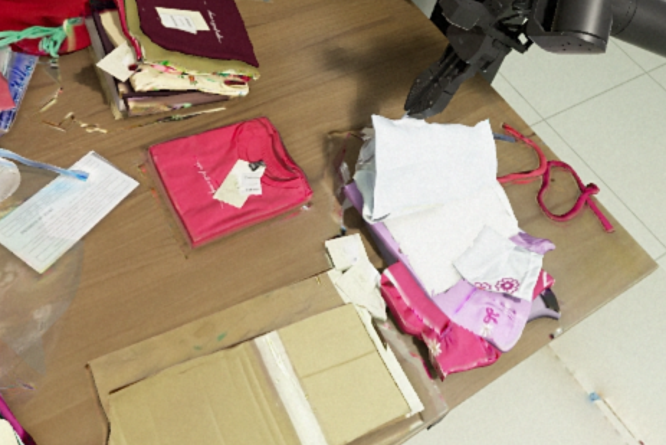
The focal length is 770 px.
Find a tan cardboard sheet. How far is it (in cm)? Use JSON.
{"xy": [249, 405], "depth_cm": 105.1}
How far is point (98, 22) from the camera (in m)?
1.343
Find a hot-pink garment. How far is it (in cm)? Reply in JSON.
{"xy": [472, 352], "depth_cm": 113.0}
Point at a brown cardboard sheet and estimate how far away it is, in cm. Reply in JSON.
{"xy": [125, 365], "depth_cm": 105.5}
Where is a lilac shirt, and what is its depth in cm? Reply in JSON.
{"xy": [502, 318], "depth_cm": 115.1}
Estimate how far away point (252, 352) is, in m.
1.100
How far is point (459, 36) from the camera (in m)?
1.155
